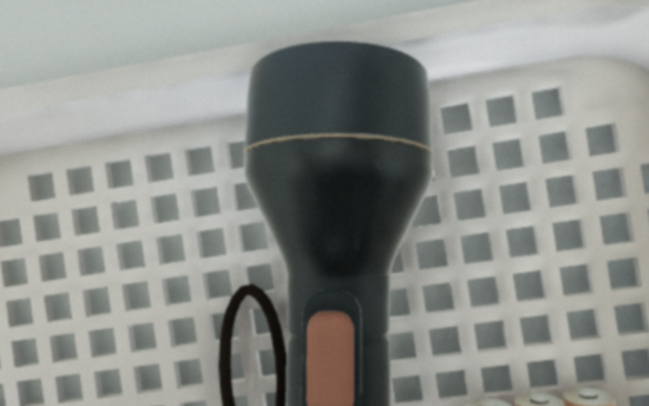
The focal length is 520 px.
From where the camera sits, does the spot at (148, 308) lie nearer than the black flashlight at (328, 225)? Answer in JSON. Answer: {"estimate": false}
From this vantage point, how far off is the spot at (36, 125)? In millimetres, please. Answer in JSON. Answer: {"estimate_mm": 163}
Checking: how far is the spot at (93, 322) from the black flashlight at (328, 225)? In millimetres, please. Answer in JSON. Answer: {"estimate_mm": 106}
